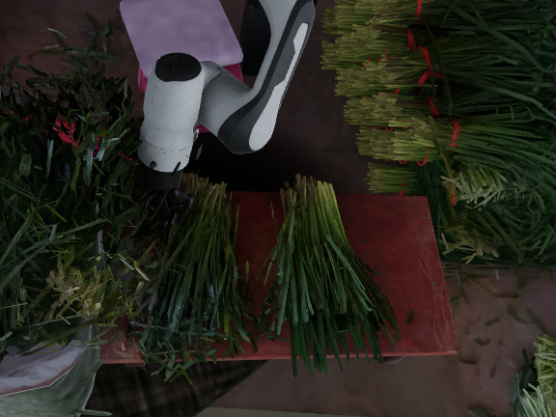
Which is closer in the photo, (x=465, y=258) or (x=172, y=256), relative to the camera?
(x=172, y=256)

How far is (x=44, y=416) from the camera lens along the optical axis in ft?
3.331

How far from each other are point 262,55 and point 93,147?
0.824m

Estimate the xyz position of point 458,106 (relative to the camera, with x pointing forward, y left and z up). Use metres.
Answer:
(1.376, -0.409, 0.228)

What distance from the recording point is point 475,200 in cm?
136.6

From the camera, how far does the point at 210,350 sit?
1010 millimetres

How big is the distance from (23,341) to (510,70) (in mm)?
1174

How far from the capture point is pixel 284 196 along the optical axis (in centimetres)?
118.5

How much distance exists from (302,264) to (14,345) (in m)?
0.528

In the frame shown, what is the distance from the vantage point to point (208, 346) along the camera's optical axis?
1.013m

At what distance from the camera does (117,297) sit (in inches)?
34.44

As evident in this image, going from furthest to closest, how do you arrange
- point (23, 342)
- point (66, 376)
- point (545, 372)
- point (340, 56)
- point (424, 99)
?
point (340, 56) > point (424, 99) > point (545, 372) > point (66, 376) > point (23, 342)

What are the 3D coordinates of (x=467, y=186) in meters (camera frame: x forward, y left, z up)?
(1.347, -0.428, 0.046)

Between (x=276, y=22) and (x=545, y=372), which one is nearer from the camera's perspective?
(x=276, y=22)

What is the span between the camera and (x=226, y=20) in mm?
1467

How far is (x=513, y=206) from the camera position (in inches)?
54.55

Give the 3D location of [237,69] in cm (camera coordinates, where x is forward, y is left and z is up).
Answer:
(144.5, 9.9, 33.4)

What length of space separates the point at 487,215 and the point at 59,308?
40.10 inches

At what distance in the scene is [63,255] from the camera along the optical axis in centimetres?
84.1

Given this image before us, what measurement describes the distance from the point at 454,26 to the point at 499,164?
0.333 meters

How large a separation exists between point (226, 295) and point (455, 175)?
2.082 ft

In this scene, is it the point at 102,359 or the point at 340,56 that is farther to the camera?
the point at 340,56

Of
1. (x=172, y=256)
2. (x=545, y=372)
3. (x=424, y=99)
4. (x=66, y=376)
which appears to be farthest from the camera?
(x=424, y=99)
